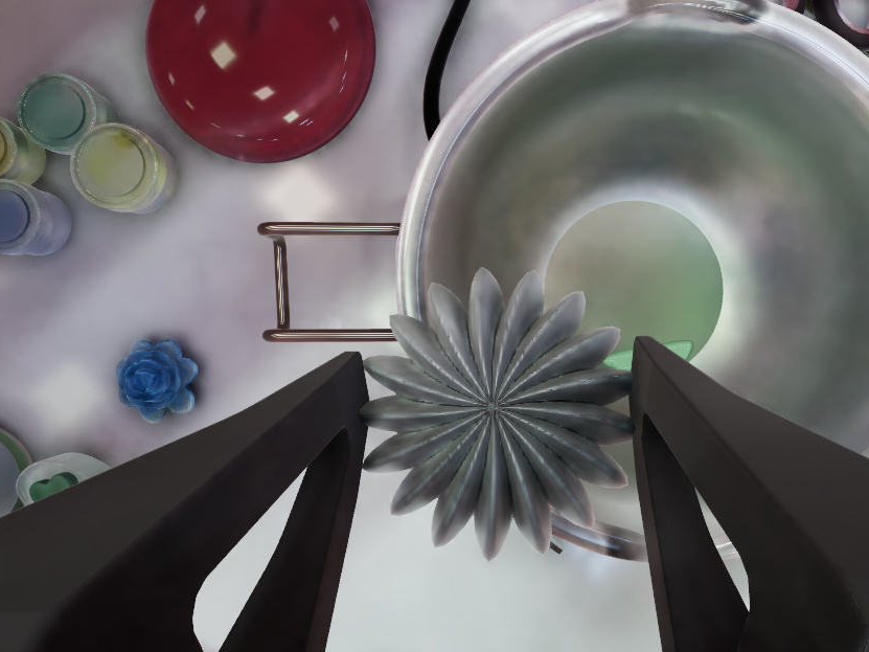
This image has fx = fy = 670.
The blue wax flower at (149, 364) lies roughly 0.223 m from the fingertips.
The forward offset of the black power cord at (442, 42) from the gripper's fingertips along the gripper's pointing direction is 0.195 m.
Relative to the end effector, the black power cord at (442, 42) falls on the left.
